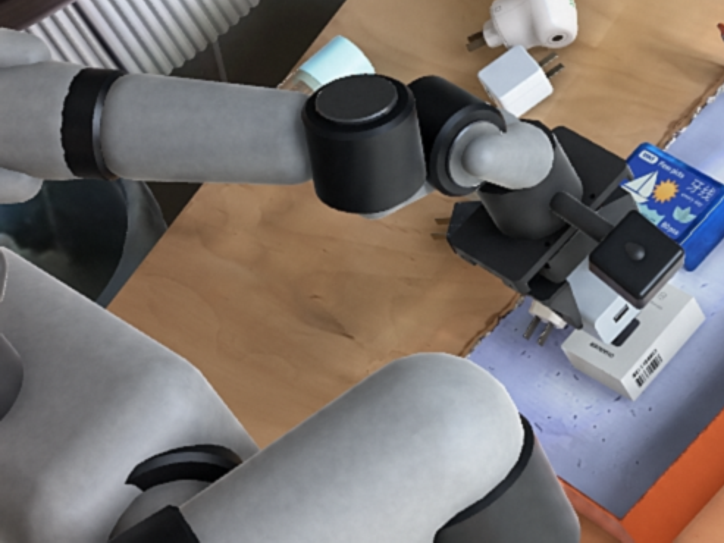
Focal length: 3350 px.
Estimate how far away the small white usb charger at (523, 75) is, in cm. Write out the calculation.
True span ~ 5.4 cm
Edges: (492, 98), (556, 53)
Apparent span = sqrt((556 - 492)**2 + (98 - 53)**2) = 78 px
Distance = focal length * true span / apparent span = 3350 * 5.4 / 78 = 231.9 cm
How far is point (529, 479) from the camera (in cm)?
148.2
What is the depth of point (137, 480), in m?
1.50
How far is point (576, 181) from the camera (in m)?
1.99
